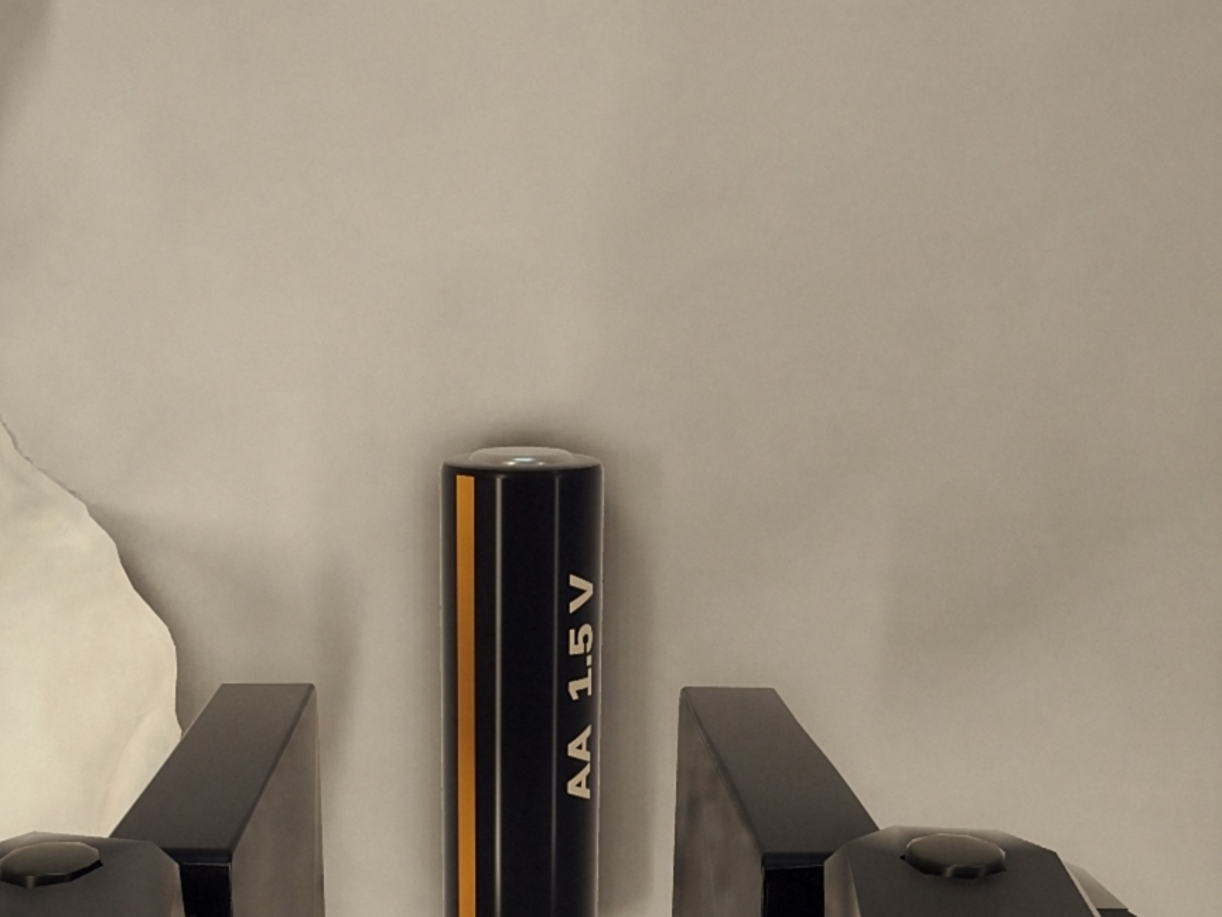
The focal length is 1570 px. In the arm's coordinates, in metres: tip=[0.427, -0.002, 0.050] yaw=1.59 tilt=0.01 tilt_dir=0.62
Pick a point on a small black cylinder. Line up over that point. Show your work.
Small black cylinder: pixel (508, 671)
Where the gripper would land: (498, 743)
Gap right in the image ≈ 0.000 m
Gap up in the image ≈ 0.007 m
Image right, in the arm's axes = (cos(yaw), sin(yaw)) = (cos(1.59), sin(1.59)) = (-0.019, 1.000)
Image up, in the arm's axes = (-sin(yaw), cos(yaw)) = (-1.000, -0.019)
Move = gap right * image right + gap up * image up = 0.000 * (-0.019, 1.000) + 0.007 * (-1.000, -0.019) = (-0.007, 0.000) m
Target = tip + move = (0.427, -0.002) + (-0.007, 0.000) = (0.420, -0.002) m
Length of the move = sqrt((-0.007)^2 + 0.000^2) = 0.007 m
Lined up before the move (within 0.02 m)? 0.007 < 0.02, so yes
